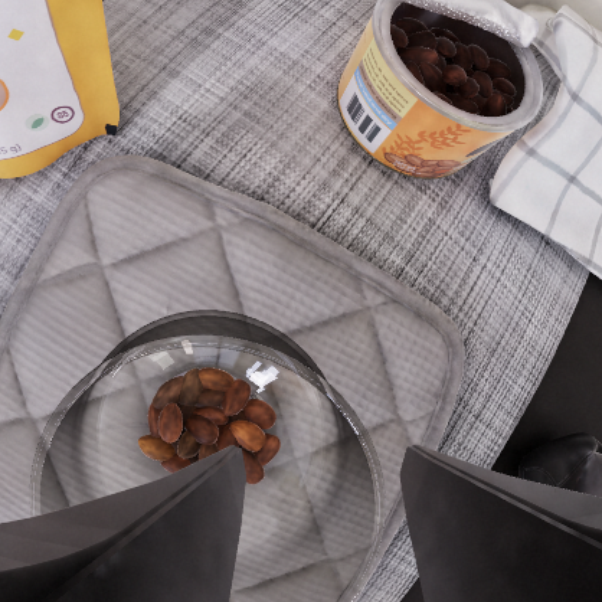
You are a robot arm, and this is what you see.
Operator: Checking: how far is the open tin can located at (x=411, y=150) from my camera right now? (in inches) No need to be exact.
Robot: ~8 in
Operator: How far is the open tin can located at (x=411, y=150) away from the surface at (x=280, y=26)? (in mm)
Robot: ~109 mm
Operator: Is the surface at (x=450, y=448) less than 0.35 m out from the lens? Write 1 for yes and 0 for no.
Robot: 1
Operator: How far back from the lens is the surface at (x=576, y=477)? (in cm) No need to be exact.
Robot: ~17 cm
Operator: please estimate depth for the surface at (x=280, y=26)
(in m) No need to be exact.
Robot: ~0.22 m
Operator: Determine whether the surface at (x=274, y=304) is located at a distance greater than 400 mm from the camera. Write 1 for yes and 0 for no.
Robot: 0
